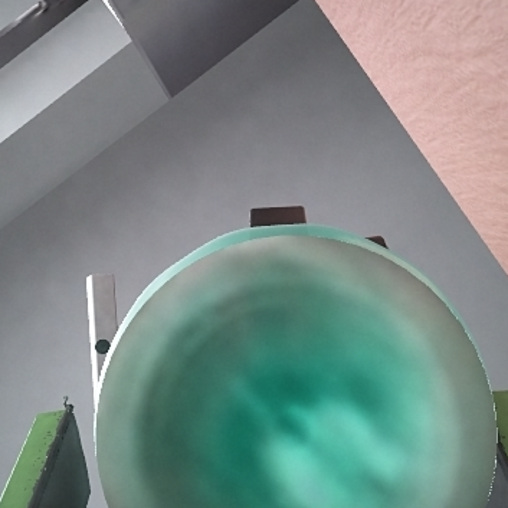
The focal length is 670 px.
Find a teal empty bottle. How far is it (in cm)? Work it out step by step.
Position in the image: (241, 412)
Edge pixels: (95, 431), (496, 431)
Span in pixels = 496 − 95 = 401 px
True span ≈ 7.2 cm
Distance from the camera = focal length × true span / span in pixels = 670 × 7.2 / 401 = 12.0 cm
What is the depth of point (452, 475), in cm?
11.8
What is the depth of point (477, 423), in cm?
11.9
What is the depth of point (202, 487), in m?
0.122
